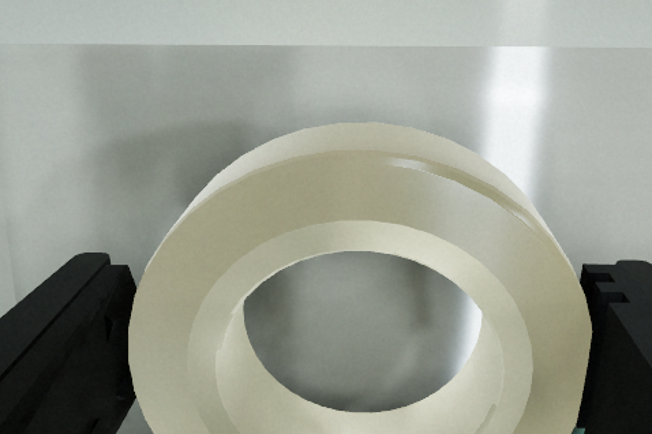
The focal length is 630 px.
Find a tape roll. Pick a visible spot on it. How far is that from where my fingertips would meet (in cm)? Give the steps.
Where the fingertips would meet: pixel (360, 325), depth ≈ 6.9 cm
Tape roll: pixel (516, 371), depth ≈ 6.3 cm
Ahead = object depth − fingertip depth = 6.3 − 6.9 = -0.6 cm
Right of the fingertips ≈ 1.6 cm
Down from the fingertips ≈ 0.4 cm
Straight-line distance = √(ahead² + right² + down²) = √((-0.6)² + 1.6² + 0.4²) = 1.8 cm
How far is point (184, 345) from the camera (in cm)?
6.3
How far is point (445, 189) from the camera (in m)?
0.056
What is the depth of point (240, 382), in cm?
7.1
